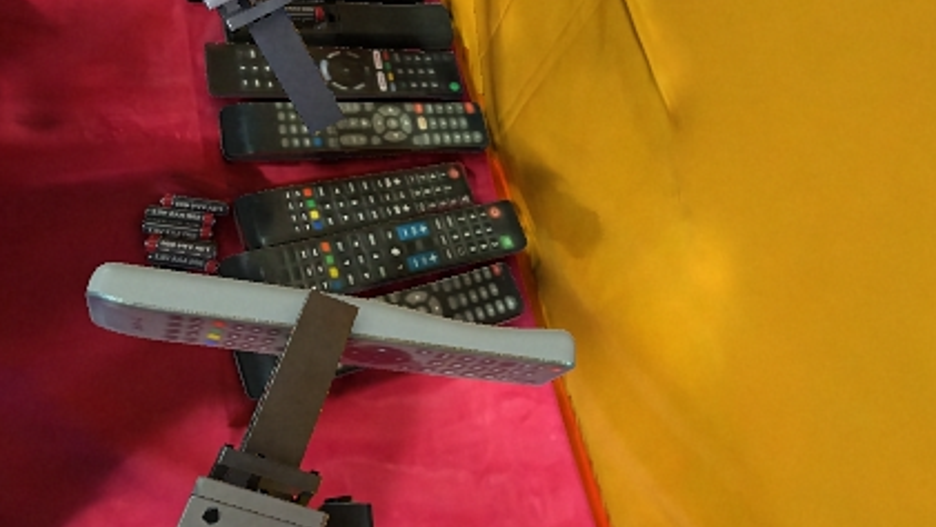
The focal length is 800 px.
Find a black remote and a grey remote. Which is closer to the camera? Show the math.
Black remote: at (363, 247), depth ≈ 57.8 cm
Grey remote: at (138, 287), depth ≈ 31.7 cm
Compare the depths: 31.7 < 57.8
Closer: grey remote
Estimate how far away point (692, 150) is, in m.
0.486
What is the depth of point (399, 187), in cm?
61.2
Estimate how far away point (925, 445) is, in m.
0.372
